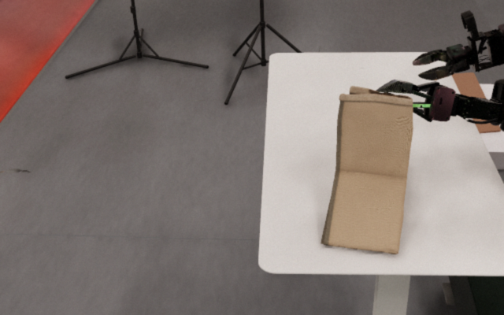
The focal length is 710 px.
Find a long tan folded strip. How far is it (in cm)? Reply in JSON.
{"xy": [383, 132], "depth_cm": 162.2}
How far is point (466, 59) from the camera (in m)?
2.041
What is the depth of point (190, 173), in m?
3.336
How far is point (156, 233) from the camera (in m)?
2.948
